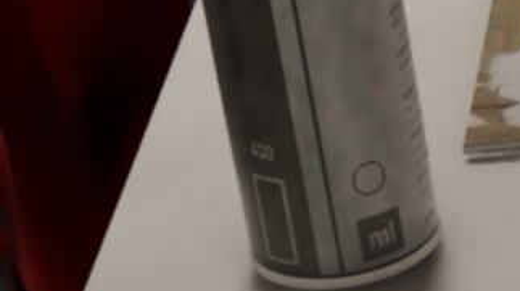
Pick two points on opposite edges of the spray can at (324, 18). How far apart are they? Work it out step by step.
True size ≈ 6.3 cm
Opposite edges: (209, 38), (403, 6)
Size in pixels = √((403 − 209)² + (38 − 6)²) = 197 px
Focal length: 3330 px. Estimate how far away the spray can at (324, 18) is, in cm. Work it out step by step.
Distance = focal length × true size ÷ size in pixels = 3330 × 6.3 ÷ 197 = 106.5 cm
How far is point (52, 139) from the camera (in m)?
1.67
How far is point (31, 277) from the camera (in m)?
1.60
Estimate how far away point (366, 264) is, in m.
1.08
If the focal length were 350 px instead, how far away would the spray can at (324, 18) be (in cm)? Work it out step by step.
Distance = focal length × true size ÷ size in pixels = 350 × 6.3 ÷ 197 = 11.2 cm
